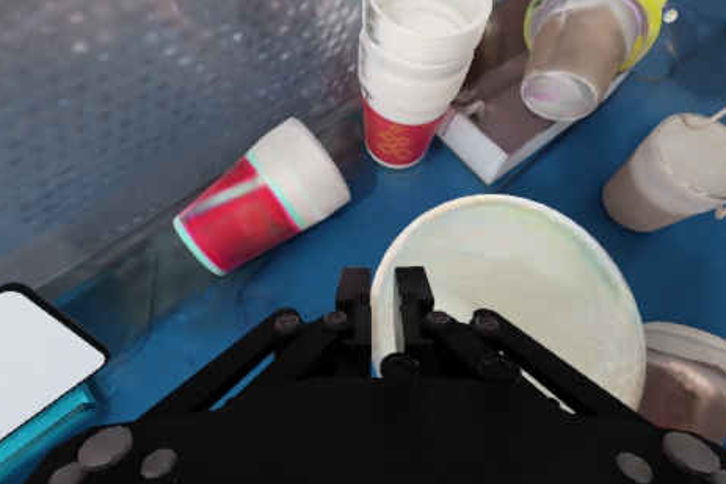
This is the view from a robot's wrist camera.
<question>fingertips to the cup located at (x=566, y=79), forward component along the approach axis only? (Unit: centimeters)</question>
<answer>About 19.5cm along the axis.</answer>
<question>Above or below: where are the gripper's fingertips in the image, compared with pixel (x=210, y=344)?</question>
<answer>The gripper's fingertips appear above pixel (x=210, y=344) in the image.</answer>
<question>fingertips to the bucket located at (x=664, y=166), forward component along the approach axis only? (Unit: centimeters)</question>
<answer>About 15.8cm along the axis.</answer>
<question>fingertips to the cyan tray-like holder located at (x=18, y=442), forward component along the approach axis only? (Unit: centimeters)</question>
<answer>About 6.1cm along the axis.</answer>
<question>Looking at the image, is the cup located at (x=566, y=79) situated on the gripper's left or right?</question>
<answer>Right, judging by the image.</answer>
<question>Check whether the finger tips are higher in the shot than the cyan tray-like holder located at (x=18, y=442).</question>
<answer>Yes.</answer>
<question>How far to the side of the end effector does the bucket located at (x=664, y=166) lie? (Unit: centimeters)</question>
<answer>Something like 19.6cm to the right.</answer>
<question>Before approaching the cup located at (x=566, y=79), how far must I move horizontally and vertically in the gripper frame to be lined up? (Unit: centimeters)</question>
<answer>Move 13.7cm to the right and 5.4cm up.</answer>
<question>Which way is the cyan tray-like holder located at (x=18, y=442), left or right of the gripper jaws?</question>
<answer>Left, no doubt.</answer>
